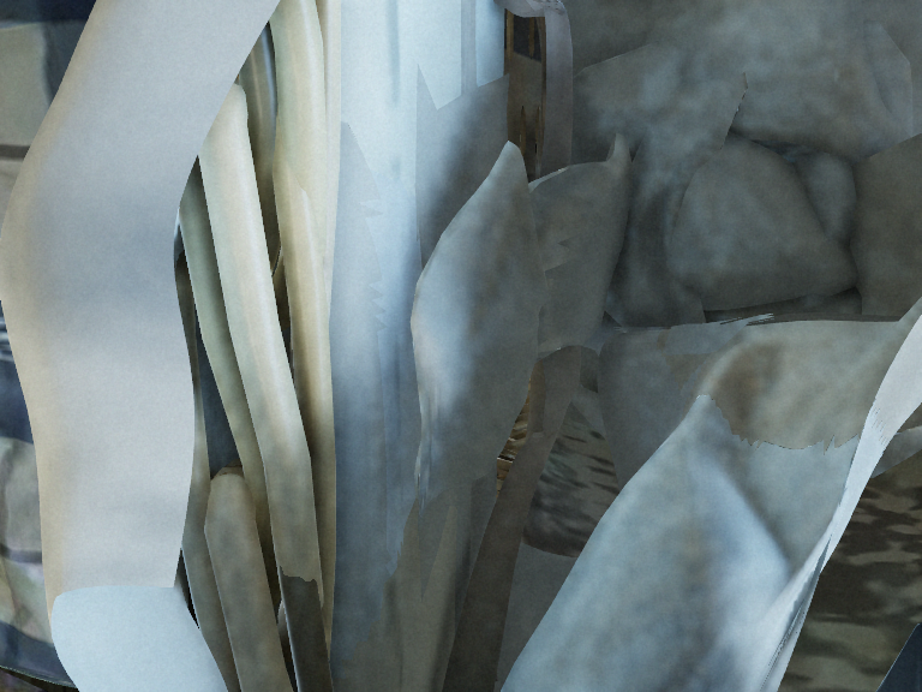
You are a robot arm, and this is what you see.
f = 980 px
**Question:** If the jaws kept going straight ahead, would they pass within 3 cm of pixel column 60, row 111? True or false?
**Answer:** False.

**Question:** In this wrist-cam shot, is pixel column 914, row 12 right of the fingers? True or false?
**Answer:** True.

**Question:** Q: lateral offset of pixel column 430, row 224 from the end effector's fingertips. In centimetres, please. Just the number. Positive means left.
**Answer:** 0.3

**Question:** Still short of pixel column 430, row 224 after the jaws advance 10 cm straight ahead? True or false?
**Answer:** False.

**Question:** How deep is pixel column 914, row 12 relative to the fingertips, in the gripper's pointing direction? In centimetres, please. Just the number.
**Answer:** 25.3

